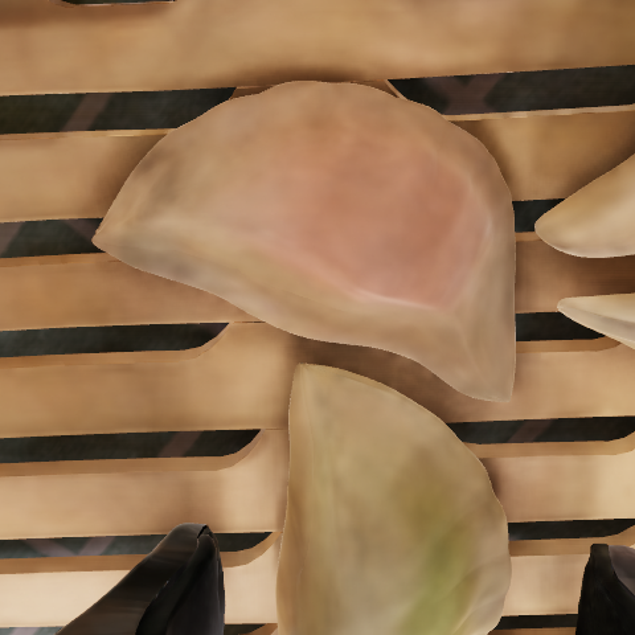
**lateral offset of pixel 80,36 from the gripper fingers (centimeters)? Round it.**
4cm to the left

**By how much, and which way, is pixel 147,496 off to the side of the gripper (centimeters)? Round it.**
3cm to the left

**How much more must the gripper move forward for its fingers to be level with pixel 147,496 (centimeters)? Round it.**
around 1cm

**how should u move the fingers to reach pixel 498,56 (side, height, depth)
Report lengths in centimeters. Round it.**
1cm to the right / 6cm up / 1cm forward

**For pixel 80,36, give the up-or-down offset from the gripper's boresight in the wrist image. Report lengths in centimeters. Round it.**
6cm up

